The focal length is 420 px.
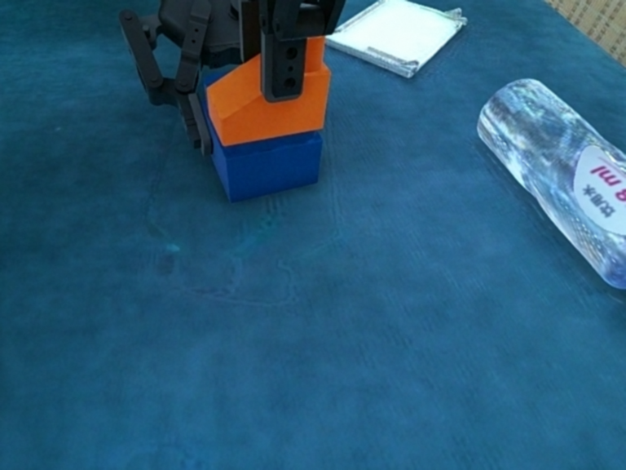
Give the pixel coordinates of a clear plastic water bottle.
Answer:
(551, 150)

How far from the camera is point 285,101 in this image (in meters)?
0.238

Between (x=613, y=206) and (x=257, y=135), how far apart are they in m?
0.208

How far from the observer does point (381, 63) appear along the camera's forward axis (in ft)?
1.343

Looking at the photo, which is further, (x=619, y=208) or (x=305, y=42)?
(x=619, y=208)

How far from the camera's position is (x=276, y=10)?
175 millimetres

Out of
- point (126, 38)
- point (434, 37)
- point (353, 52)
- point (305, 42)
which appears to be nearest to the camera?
point (305, 42)

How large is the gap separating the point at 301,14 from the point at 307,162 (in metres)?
0.115

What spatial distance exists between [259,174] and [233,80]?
0.192 feet

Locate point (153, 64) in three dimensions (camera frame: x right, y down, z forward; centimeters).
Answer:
(-10.6, -11.3, 28.1)

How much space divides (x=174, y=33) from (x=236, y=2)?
49 mm

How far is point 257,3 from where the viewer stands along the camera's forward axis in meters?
0.223

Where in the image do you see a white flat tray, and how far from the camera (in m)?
[372,31], 0.444 m

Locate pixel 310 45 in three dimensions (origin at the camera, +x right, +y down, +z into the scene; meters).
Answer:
(-0.001, -0.099, 0.221)

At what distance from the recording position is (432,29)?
1.516ft

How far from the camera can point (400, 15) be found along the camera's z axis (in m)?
0.475

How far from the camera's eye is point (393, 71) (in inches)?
16.05

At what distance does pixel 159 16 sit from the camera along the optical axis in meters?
0.295

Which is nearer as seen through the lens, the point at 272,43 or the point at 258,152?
the point at 272,43
